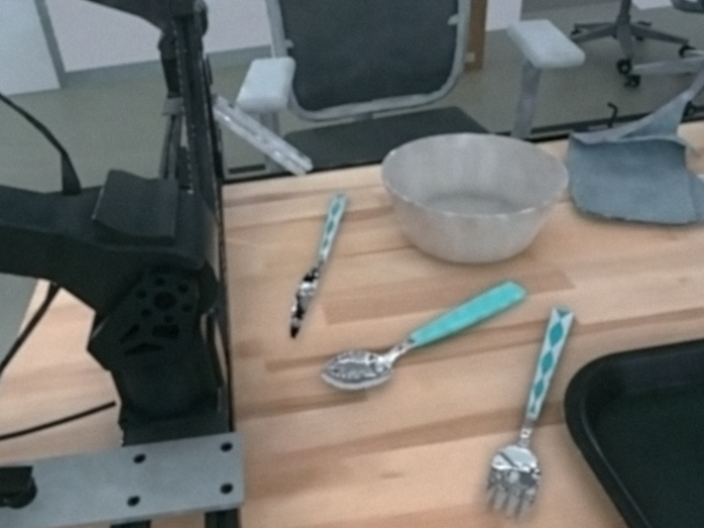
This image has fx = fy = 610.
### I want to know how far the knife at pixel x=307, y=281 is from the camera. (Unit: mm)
560 mm

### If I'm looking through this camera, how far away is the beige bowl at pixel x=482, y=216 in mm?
521 mm

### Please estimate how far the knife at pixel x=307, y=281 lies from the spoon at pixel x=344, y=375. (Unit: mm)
126 mm

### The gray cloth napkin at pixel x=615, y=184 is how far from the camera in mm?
681 mm

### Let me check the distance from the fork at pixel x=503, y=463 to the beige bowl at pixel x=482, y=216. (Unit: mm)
203 mm

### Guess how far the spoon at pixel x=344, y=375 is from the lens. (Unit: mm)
459 mm

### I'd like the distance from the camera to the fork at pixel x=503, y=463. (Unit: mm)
403 mm

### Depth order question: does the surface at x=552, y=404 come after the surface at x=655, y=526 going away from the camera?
yes

